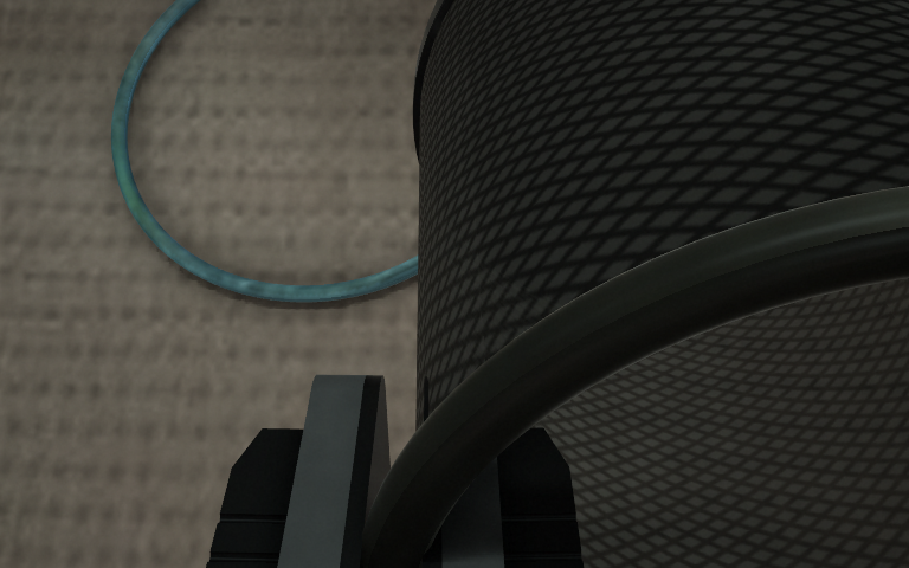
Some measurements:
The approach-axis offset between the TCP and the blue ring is 20.8 cm.
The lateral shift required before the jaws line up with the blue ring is 9.9 cm to the left.
